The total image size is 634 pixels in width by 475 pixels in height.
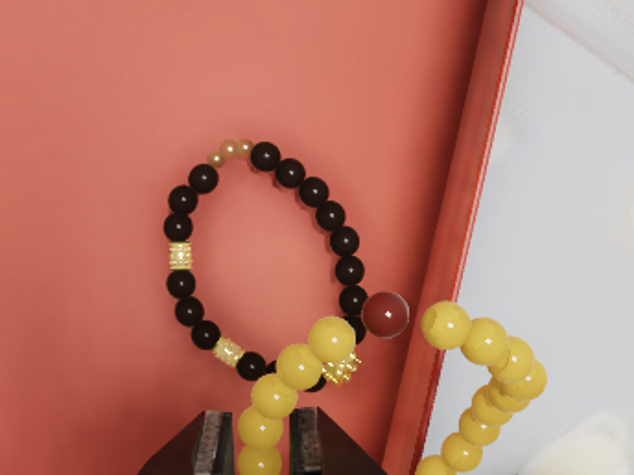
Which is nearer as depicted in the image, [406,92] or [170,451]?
[170,451]

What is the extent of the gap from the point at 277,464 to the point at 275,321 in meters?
0.092

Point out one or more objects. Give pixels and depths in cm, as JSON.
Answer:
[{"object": "black bead bracelet", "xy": [177, 282], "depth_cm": 24.9}, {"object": "yellow bead bracelet", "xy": [515, 391], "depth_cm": 16.4}]

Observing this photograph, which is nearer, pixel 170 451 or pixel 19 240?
pixel 170 451

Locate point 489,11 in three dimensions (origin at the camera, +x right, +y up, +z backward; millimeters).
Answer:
(44, 58, -249)

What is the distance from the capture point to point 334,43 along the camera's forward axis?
257 mm

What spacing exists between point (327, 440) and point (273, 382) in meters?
0.014

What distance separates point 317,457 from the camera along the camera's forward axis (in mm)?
158

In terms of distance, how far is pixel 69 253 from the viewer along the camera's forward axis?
259 mm

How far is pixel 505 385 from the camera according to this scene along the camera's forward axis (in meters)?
0.165

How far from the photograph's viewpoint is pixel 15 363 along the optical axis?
0.852 feet

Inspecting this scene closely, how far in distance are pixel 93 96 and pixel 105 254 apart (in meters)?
0.044

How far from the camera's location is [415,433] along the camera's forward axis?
0.214m

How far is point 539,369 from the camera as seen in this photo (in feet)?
0.539

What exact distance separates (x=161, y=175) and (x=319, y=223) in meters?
0.046

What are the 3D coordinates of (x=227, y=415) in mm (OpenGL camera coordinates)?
(-16, -32, -166)

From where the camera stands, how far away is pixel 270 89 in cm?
25.7

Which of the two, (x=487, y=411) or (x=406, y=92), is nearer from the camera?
(x=487, y=411)
